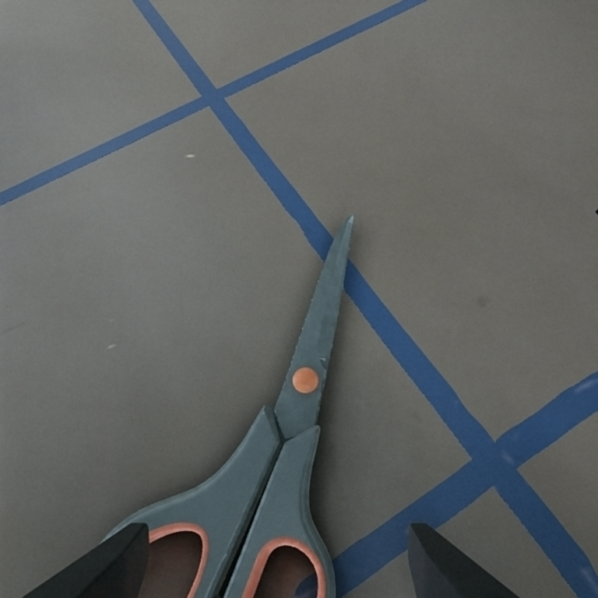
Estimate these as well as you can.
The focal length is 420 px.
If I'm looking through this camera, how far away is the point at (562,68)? Around 0.233 m
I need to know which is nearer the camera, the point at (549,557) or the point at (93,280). The point at (549,557)
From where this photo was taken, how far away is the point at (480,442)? Around 0.152 m
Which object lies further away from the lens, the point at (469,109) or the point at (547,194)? The point at (469,109)
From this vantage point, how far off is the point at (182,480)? Around 0.158 m
